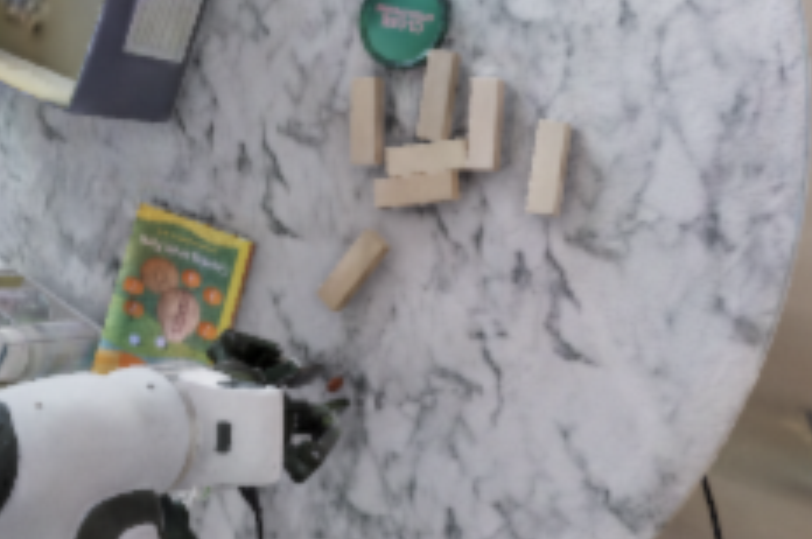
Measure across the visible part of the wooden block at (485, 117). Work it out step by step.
True span ≈ 7.7 cm
Opposite edges: (483, 171), (488, 77)
Span in pixels = sqrt((488 - 483)^2 + (171 - 77)^2) = 94 px
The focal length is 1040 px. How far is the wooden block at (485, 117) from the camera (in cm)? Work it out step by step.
Depth = focal length * true span / span in pixels = 1040 * 7.7 / 94 = 85.2 cm
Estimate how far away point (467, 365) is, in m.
0.86
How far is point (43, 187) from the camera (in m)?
1.06
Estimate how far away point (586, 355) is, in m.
0.82
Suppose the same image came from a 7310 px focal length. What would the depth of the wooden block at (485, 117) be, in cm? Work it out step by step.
Depth = focal length * true span / span in pixels = 7310 * 7.7 / 94 = 598.8 cm
